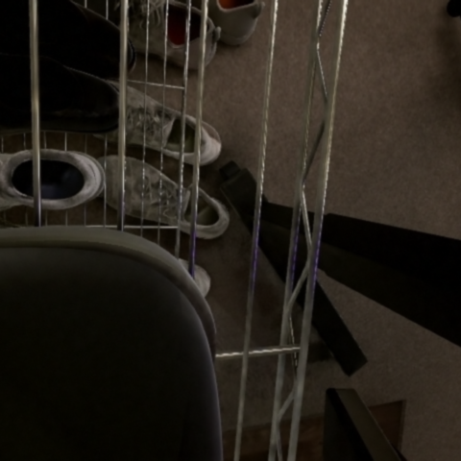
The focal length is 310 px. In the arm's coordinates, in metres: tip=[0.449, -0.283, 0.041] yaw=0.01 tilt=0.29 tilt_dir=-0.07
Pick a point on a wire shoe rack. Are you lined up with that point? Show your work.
Wire shoe rack: pixel (298, 391)
Going straight down, the gripper lands at: (206, 342)
Gap right in the image ≈ 0.056 m
Gap up in the image ≈ -0.054 m
Image right, in the arm's axes = (cos(yaw), sin(yaw)) = (cos(0.01), sin(0.01)) = (1.000, 0.010)
Image up, in the arm's axes = (-sin(yaw), cos(yaw)) = (-0.010, 1.000)
Move = gap right × image right + gap up × image up = 0.056 × (1.000, 0.010) + (-0.054) × (-0.010, 1.000) = (0.057, -0.053) m
Target = tip + move = (0.449, -0.283) + (0.057, -0.053) = (0.506, -0.336) m
Length of the move = √(0.057² + (-0.053)²) = 0.078 m
Lined up (within 0.02 m)? 0.078 ≥ 0.02, so no
